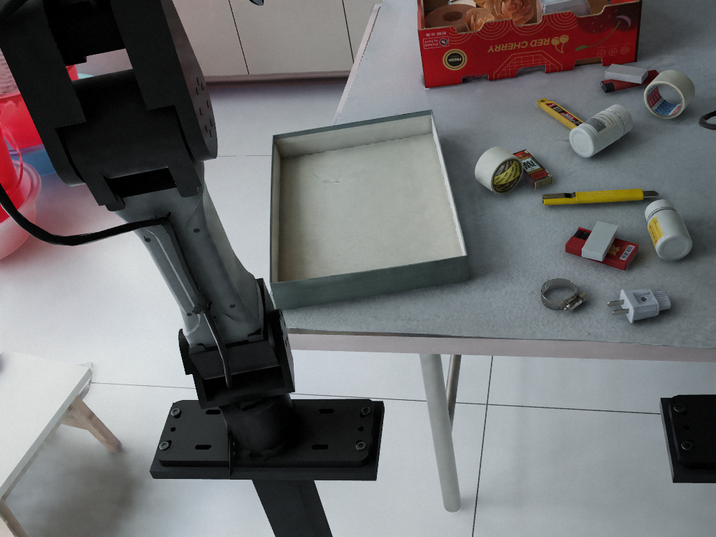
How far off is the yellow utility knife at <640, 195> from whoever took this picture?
Close to 38.9 inches.

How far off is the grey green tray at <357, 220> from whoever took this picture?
Close to 40.9 inches.

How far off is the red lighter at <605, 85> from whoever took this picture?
Close to 45.9 inches.

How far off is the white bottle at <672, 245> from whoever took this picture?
Close to 35.6 inches.

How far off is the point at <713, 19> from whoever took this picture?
Close to 50.1 inches.

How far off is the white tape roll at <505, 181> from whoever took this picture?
Close to 41.5 inches.

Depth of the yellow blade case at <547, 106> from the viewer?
Roughly 45.5 inches from the viewpoint.

